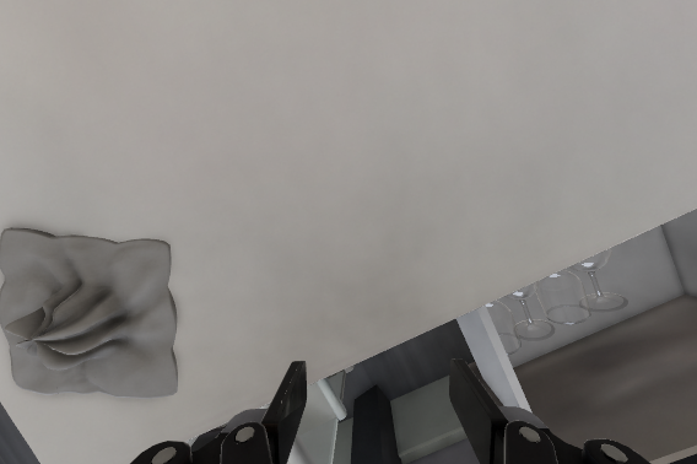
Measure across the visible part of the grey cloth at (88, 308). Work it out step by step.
True span ~ 13.1 cm
Opposite edges: (85, 393), (91, 237)
Apparent span = sqrt((91 - 85)**2 + (393 - 237)**2) = 156 px
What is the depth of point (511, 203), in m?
0.183
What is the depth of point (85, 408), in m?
0.200
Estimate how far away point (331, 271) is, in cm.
18.8
